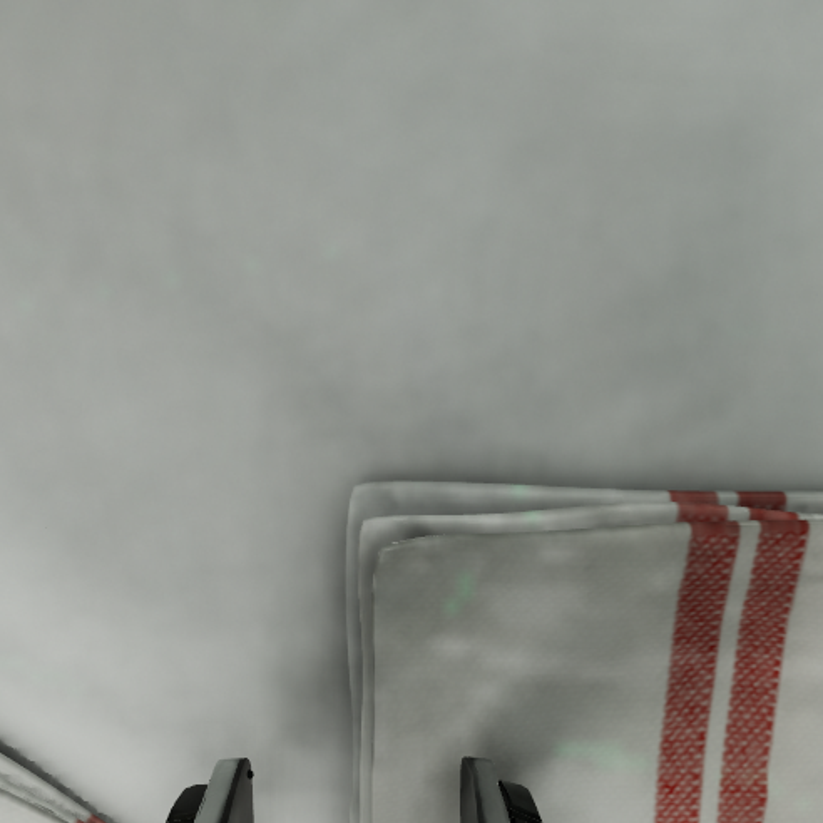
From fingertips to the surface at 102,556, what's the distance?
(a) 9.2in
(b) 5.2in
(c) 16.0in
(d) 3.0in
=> d
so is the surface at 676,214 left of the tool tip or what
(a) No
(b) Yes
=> a
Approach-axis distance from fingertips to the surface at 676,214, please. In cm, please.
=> 1.1cm
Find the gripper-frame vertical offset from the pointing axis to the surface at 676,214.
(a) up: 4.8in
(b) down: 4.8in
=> a
